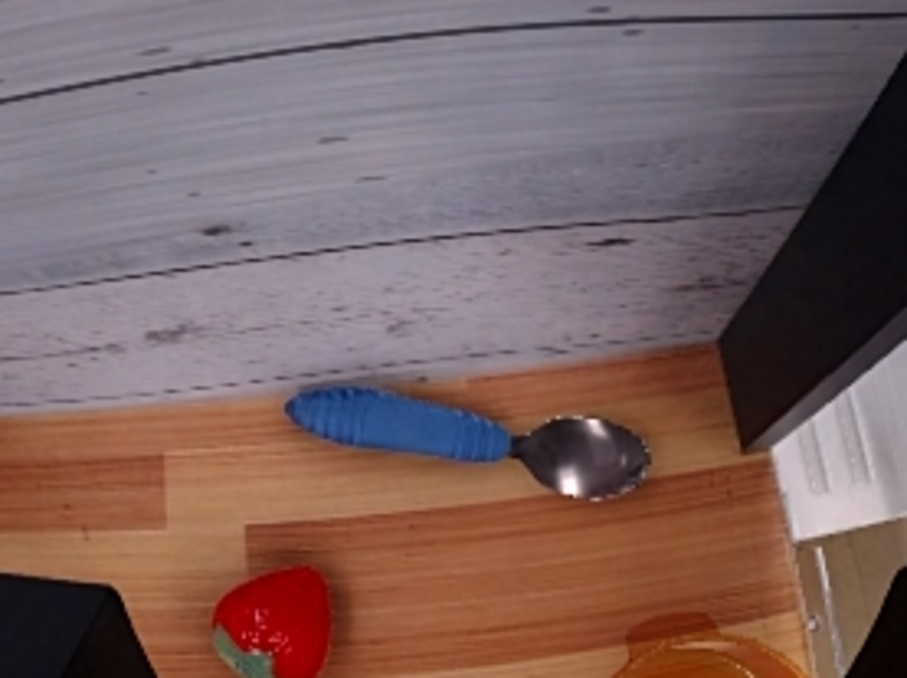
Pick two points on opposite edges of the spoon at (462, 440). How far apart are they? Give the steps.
Actual span ≈ 13.6 cm
Edges: (284, 415), (647, 467)
Span in the image = √((647 − 284)² + (467 − 415)²) = 367 px
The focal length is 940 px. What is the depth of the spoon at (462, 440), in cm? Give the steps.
Depth = focal length × actual span ÷ span in the image = 940 × 13.6 ÷ 367 = 34.8 cm
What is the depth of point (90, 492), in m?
0.33
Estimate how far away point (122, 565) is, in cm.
32.2
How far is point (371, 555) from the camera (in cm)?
32.6
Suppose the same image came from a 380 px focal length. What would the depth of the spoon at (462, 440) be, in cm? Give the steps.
Depth = focal length × actual span ÷ span in the image = 380 × 13.6 ÷ 367 = 14.1 cm
